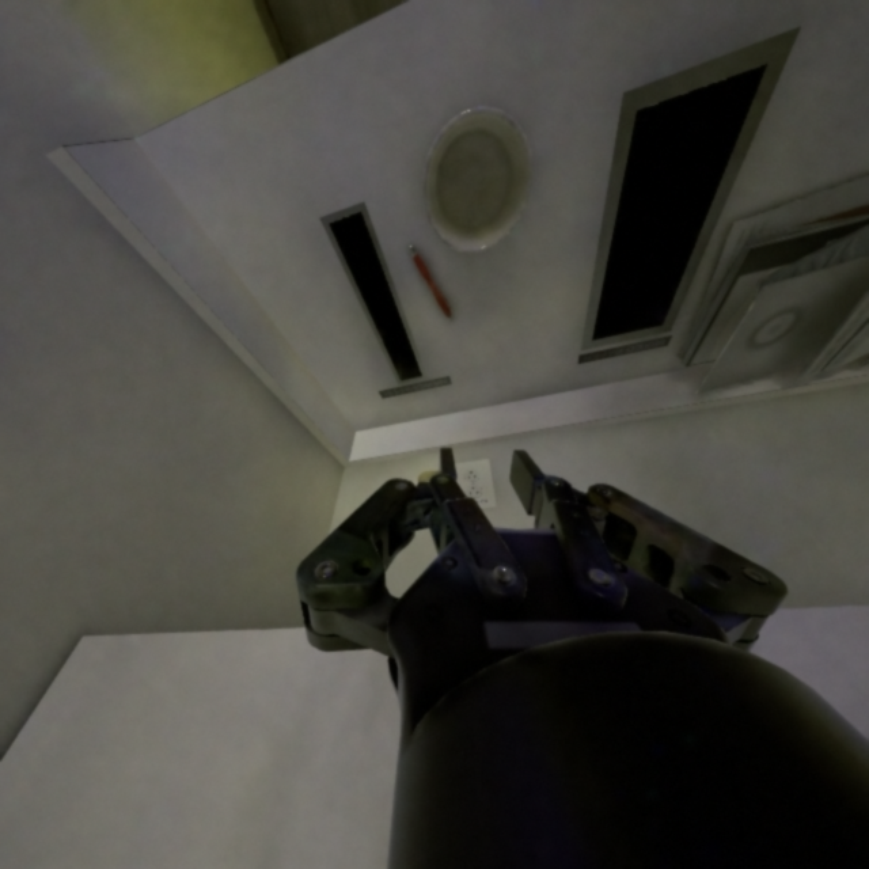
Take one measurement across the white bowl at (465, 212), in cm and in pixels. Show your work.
Real size: about 12.8 cm
Edge pixels: (422, 179), (531, 179)
Size in the image = 531 - 422 = 109 px
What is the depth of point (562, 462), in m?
0.57
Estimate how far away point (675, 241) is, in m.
0.46
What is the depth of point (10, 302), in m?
0.24
